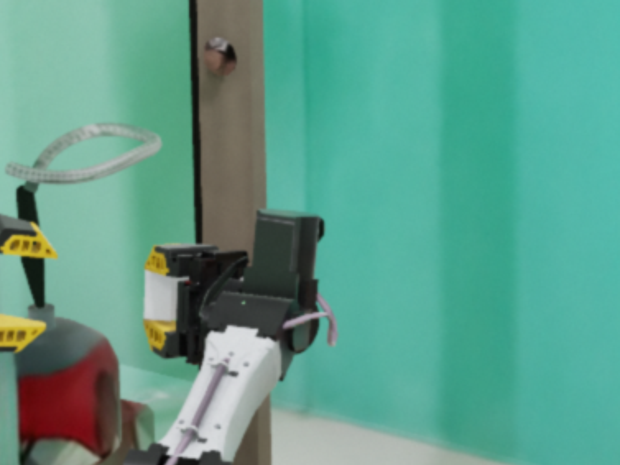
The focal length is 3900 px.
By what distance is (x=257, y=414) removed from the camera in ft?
12.567

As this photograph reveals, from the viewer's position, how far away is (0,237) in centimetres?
365.7

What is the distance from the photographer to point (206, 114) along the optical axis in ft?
12.311

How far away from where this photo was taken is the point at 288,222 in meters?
3.469

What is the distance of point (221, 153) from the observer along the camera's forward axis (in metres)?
3.757

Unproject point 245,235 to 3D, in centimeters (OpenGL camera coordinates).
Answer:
(-6.2, -0.3, -377.0)

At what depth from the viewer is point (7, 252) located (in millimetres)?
3665

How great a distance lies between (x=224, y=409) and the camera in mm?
3320

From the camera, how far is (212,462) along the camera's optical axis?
10.688 feet

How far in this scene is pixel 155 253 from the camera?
11.845ft

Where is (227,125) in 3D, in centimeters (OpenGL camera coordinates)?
(-7.9, 10.3, -374.1)
